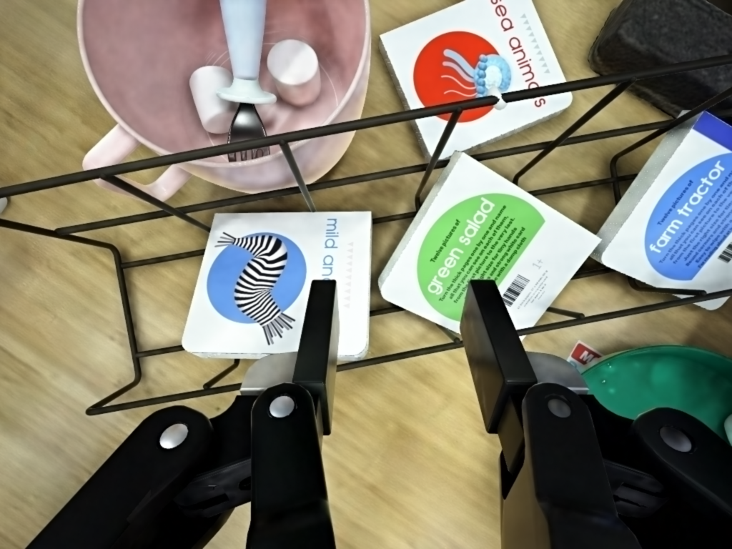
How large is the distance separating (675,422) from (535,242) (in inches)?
5.93

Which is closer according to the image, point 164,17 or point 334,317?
point 334,317

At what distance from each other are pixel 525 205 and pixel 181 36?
221mm

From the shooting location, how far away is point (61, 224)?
0.24m

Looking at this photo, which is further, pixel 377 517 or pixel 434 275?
pixel 377 517

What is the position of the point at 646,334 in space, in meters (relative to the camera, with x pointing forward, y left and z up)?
(0.245, -0.190, -0.041)

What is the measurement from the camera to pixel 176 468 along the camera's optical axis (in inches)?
2.37

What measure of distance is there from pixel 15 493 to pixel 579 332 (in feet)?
1.27

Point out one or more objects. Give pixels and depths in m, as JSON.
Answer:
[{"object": "white cylinder", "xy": [296, 56], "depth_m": 0.207}, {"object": "black wire rack", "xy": [626, 76], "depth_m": 0.134}]

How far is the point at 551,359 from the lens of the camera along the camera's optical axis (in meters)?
0.09

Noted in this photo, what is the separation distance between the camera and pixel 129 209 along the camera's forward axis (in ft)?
0.79

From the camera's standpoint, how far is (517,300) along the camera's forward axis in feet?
0.72

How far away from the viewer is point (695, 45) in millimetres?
217

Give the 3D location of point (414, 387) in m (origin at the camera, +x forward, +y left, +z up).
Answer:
(0.242, -0.033, -0.075)

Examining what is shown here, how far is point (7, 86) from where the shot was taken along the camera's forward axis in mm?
241

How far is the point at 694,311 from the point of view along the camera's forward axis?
24.6cm

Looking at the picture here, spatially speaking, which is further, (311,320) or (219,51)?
(219,51)

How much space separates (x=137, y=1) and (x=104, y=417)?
24.5 centimetres
